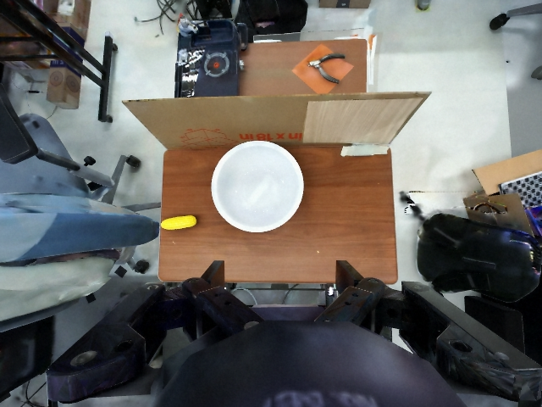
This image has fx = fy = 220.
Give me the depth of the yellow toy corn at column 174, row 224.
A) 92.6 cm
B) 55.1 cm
B
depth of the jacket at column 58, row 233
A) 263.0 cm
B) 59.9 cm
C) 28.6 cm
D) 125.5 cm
B
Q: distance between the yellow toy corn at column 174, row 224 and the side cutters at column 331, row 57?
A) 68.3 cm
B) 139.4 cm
A
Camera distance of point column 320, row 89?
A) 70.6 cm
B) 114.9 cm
A
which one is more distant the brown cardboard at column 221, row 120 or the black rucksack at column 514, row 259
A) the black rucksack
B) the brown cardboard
A
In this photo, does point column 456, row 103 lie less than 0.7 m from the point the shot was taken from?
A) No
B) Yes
A
